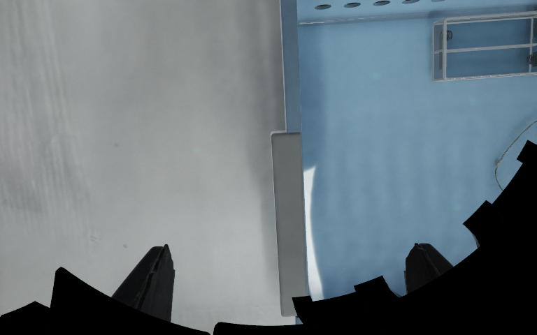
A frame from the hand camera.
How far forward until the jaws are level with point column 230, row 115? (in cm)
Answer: Roughly 12.4 cm
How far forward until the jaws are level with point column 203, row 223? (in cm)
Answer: Roughly 8.9 cm
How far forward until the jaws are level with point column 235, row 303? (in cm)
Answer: Roughly 6.0 cm
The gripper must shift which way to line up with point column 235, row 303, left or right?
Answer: Left
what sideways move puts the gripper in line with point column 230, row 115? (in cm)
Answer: 3.0 cm left
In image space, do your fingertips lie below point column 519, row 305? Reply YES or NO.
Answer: NO
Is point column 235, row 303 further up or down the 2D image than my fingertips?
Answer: Down
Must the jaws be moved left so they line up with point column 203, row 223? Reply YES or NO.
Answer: YES
